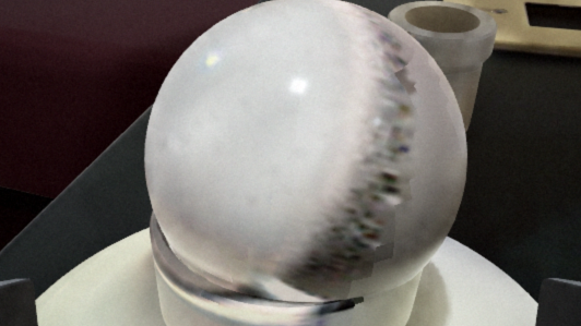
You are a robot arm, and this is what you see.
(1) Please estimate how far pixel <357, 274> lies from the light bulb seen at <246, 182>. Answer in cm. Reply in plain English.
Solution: Just about 2.3 centimeters.
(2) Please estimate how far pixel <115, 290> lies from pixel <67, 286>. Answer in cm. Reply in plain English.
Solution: Just about 2.4 centimeters.
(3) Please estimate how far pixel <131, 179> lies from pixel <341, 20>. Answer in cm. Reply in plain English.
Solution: Just about 15.2 centimeters.
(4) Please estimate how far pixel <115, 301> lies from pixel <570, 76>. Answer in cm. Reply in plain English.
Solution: Just about 25.1 centimeters.
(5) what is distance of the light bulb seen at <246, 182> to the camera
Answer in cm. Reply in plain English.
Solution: Roughly 9.8 centimeters.
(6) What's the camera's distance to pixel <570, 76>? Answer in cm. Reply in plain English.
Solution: Roughly 31.8 centimeters.
